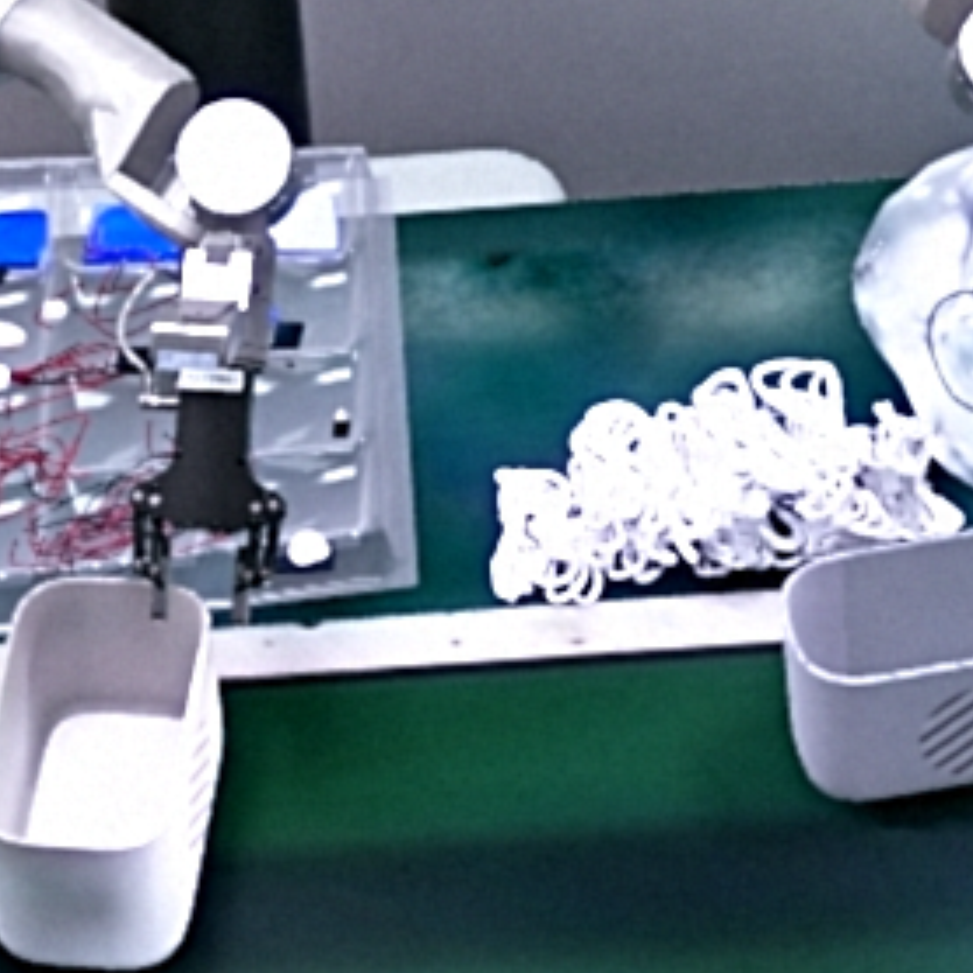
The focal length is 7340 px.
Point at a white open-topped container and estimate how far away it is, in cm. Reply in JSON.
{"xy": [117, 785], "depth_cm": 437.3}
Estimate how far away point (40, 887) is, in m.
4.228
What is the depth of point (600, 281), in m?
4.633
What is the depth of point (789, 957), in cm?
424.1
